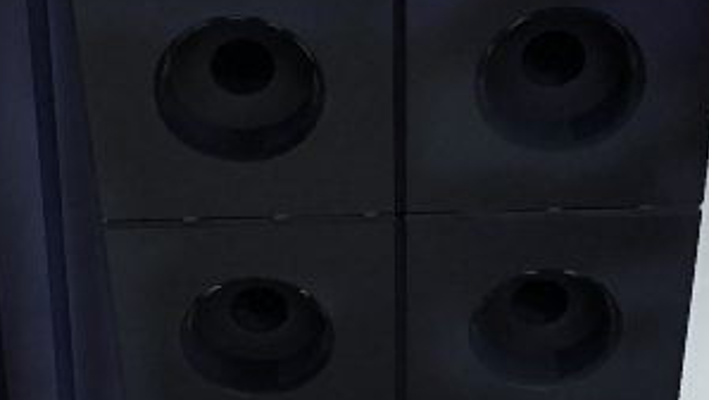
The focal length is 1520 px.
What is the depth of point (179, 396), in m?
0.107
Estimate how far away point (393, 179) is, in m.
0.097
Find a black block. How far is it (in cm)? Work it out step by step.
Pixel: (479, 251)
Endpoints: (95, 202), (701, 202)
Size in pixels = 701 - 95 = 606 px
Actual size ≈ 3.9 cm
Distance = focal length · actual size / size in pixels = 1520 · 3.9 / 606 = 9.8 cm
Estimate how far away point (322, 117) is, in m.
0.095
